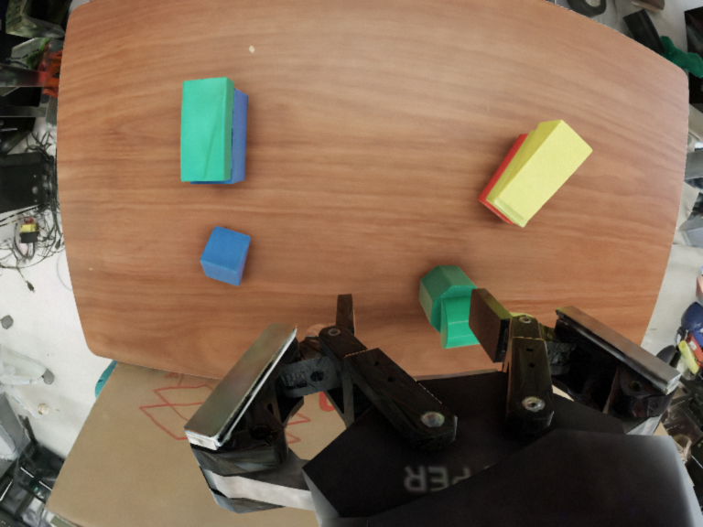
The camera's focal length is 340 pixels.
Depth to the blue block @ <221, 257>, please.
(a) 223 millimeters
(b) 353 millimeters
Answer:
(a) 223 millimeters
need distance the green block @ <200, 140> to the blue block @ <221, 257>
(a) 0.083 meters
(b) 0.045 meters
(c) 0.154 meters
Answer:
(a) 0.083 meters
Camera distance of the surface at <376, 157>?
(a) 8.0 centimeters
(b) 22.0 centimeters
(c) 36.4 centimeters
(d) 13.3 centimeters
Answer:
(b) 22.0 centimeters
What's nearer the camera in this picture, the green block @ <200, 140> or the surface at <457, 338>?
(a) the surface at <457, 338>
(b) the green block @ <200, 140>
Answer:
(b) the green block @ <200, 140>
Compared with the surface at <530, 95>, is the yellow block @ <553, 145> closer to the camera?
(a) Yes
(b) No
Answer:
(a) Yes
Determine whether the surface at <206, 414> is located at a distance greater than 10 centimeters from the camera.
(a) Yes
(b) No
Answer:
(b) No
